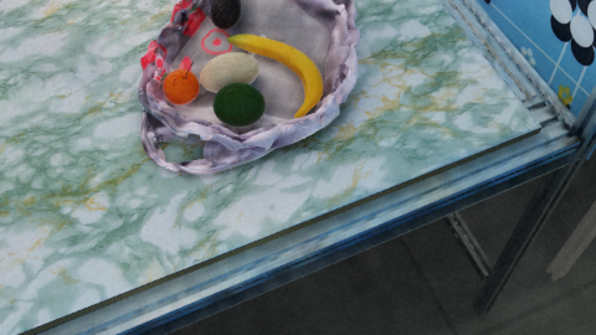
<question>Set the gripper width for the orange fruit located at <184, 88>: how wide is it?</question>
<answer>5.2 cm.</answer>
<question>Measure the width of the deep green fruit located at <246, 99> from the image.</question>
<answer>7.4 cm.</answer>
<question>How much distance lies between the dark avocado located at <227, 19> and the orange fruit located at <184, 88>, point to point?</question>
<answer>15.0 cm.</answer>
<question>Between the deep green fruit located at <246, 99> and the beige fruit located at <225, 75>, what's the distance?</question>
<answer>5.4 cm.</answer>
